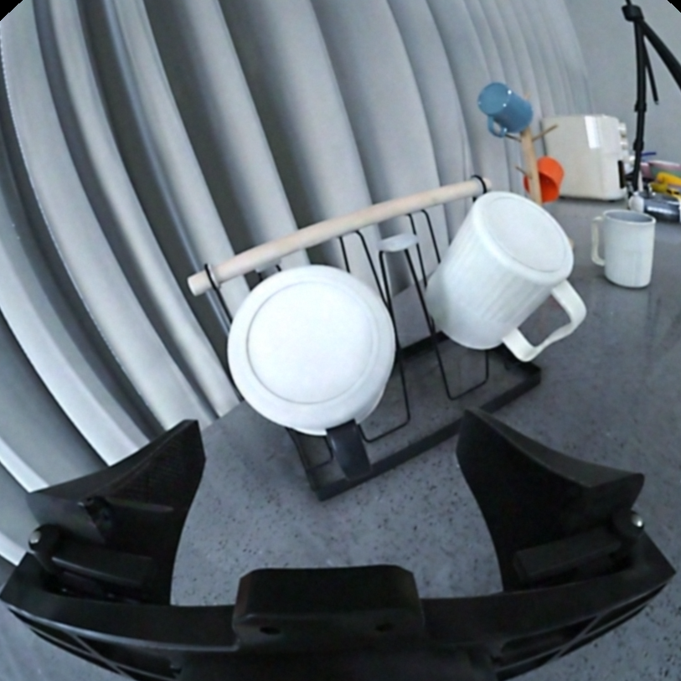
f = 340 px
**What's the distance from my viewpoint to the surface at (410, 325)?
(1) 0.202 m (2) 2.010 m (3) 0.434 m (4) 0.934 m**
3

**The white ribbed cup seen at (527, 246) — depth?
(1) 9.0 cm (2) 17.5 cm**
2

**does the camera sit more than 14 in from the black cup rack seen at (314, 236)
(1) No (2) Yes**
1

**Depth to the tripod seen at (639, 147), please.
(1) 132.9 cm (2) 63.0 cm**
2

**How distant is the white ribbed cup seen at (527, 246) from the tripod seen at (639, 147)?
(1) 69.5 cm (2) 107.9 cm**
2

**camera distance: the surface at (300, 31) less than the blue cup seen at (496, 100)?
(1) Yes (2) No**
1

